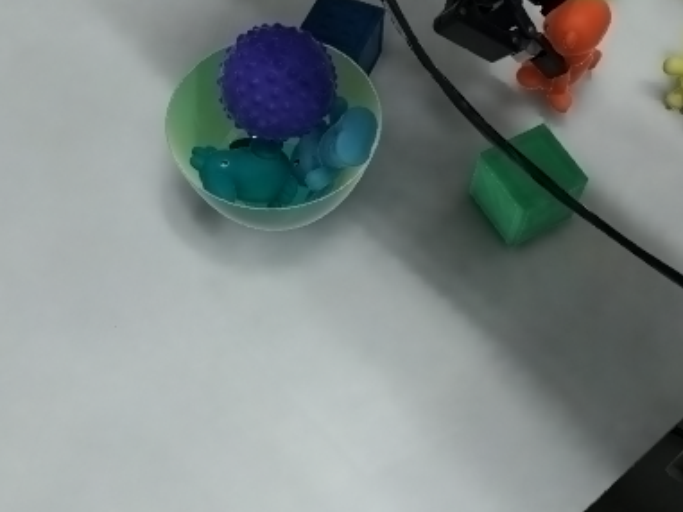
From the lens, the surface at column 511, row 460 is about 66 cm away.
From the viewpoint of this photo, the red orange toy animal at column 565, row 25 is 71 cm away.
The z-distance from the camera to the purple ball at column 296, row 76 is 66 cm.
